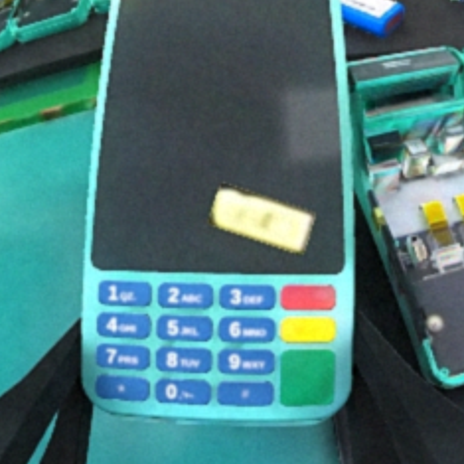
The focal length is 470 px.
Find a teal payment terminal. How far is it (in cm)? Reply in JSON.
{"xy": [243, 314], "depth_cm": 11.9}
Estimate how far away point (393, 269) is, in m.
0.215
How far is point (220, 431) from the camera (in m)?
0.213
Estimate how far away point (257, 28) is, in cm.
13.5
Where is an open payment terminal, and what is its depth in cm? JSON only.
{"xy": [453, 237], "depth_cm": 22.4}
